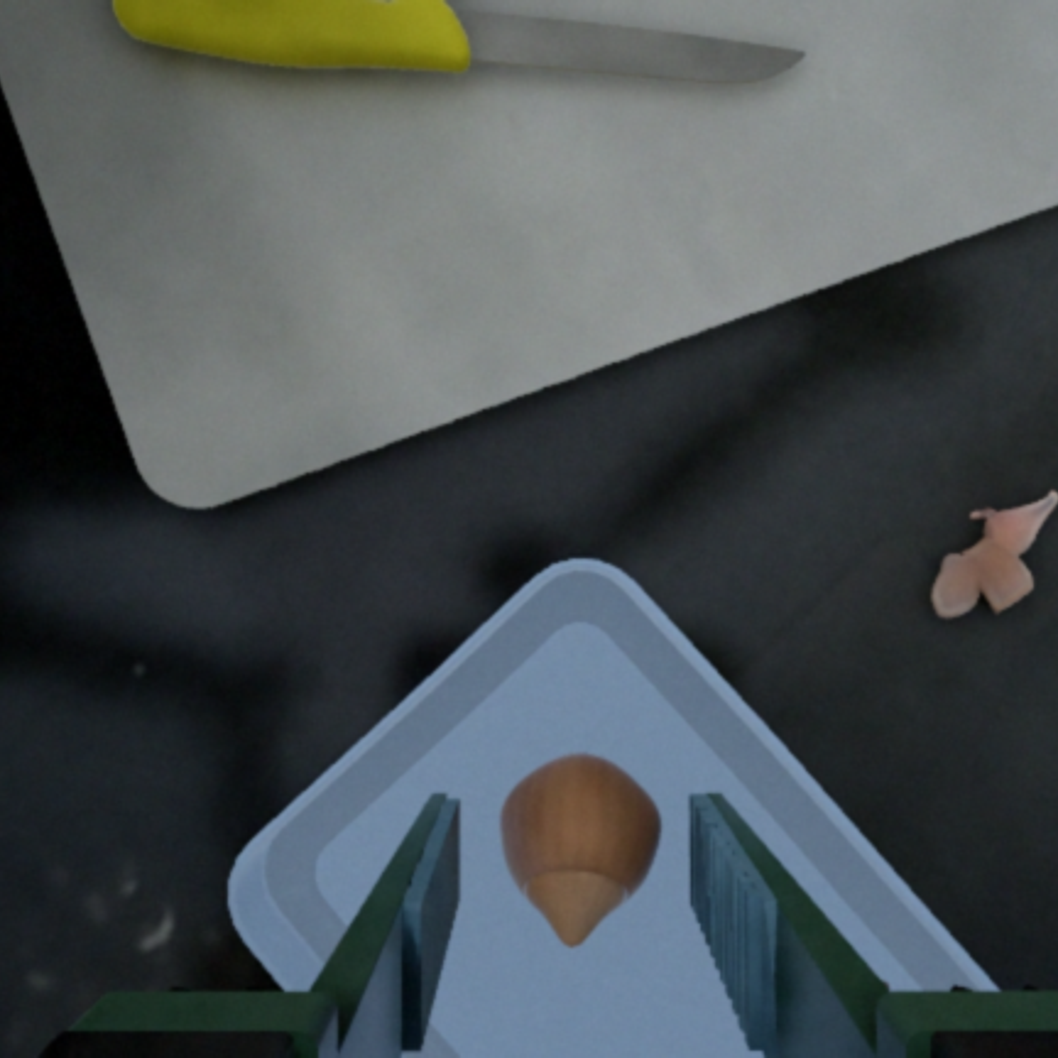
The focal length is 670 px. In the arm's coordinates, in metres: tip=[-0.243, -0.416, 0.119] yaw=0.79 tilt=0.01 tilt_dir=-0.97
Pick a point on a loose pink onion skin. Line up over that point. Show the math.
Loose pink onion skin: pixel (958, 581)
Spot straight below the gripper: (572, 803)
Offset right in the picture ≈ 0.103 m
Offset up in the picture ≈ 0.057 m
Picture right, in the arm's axes = (cos(yaw), sin(yaw)) = (cos(0.79), sin(0.79)) = (0.704, 0.710)
Picture up, in the arm's axes = (-sin(yaw), cos(yaw)) = (-0.710, 0.704)
Move = offset right × picture right + offset up × picture up = 0.103 × (0.704, 0.710) + 0.057 × (-0.710, 0.704) = (0.032, 0.113) m
Goal = tip + move = (-0.243, -0.416) + (0.032, 0.113) = (-0.211, -0.303) m
Distance to move = √(0.032² + 0.113²) = 0.117 m
Lined up before moving (within 0.02 m)? 0.117 ≥ 0.02, so no
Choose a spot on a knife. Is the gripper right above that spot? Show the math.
Knife: pixel (456, 35)
Spot straight below the gripper: (572, 803)
Offset right in the picture ≈ -0.029 m
Offset up in the picture ≈ 0.200 m
Picture right, in the arm's axes = (cos(yaw), sin(yaw)) = (cos(0.79), sin(0.79)) = (0.704, 0.710)
Picture up, in the arm's axes = (-sin(yaw), cos(yaw)) = (-0.710, 0.704)
Move = offset right × picture right + offset up × picture up = -0.029 × (0.704, 0.710) + 0.200 × (-0.710, 0.704) = (-0.162, 0.120) m
Goal = tip + move = (-0.243, -0.416) + (-0.162, 0.120) = (-0.405, -0.296) m
Distance to move = √((-0.162)² + 0.120²) = 0.202 m
Lined up (within 0.02 m)? 0.202 ≥ 0.02, so no
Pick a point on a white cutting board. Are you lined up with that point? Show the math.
White cutting board: pixel (268, 353)
Spot straight below the gripper: (572, 803)
Offset right in the picture ≈ -0.081 m
Offset up in the picture ≈ 0.118 m
Picture right, in the arm's axes = (cos(yaw), sin(yaw)) = (cos(0.79), sin(0.79)) = (0.704, 0.710)
Picture up, in the arm's axes = (-sin(yaw), cos(yaw)) = (-0.710, 0.704)
Move = offset right × picture right + offset up × picture up = -0.081 × (0.704, 0.710) + 0.118 × (-0.710, 0.704) = (-0.141, 0.026) m
Goal = tip + move = (-0.243, -0.416) + (-0.141, 0.026) = (-0.384, -0.390) m
Distance to move = √((-0.141)² + 0.026²) = 0.143 m
Lined up (within 0.02 m)? 0.143 ≥ 0.02, so no
